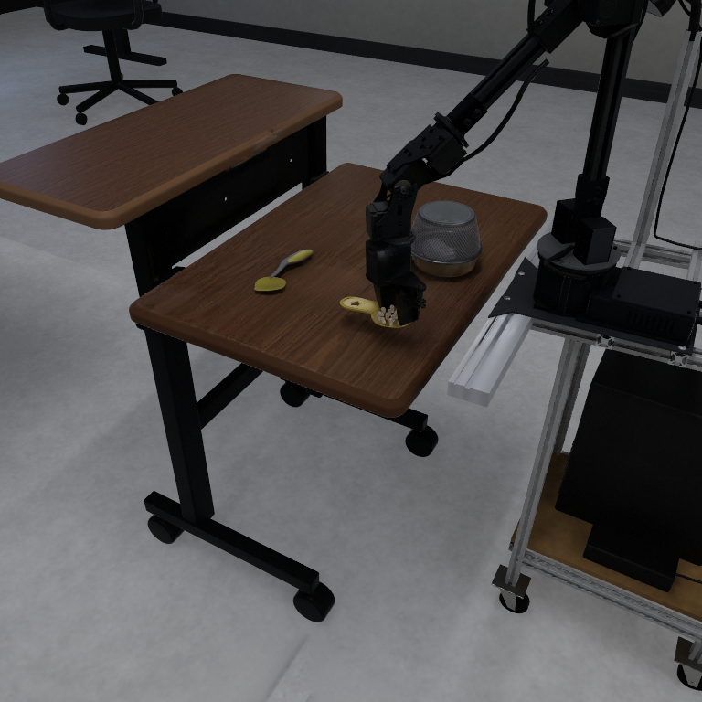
What's the depth to the silver mesh basket at (x=443, y=233)?
(1) 0.948 meters
(2) 1.673 meters
(3) 2.951 meters
1
Which is further off, the yellow hairbrush at (x=345, y=303) or the spot at (x=460, y=158)?
(1) the spot at (x=460, y=158)
(2) the yellow hairbrush at (x=345, y=303)
2
how far between the yellow hairbrush at (x=345, y=303) and the silver mesh basket at (x=443, y=233)
(1) 0.316 meters
(2) 0.183 meters
2
does the camera sit more than 0.55 meters from the spot at (x=483, y=223)
(1) No
(2) Yes
2
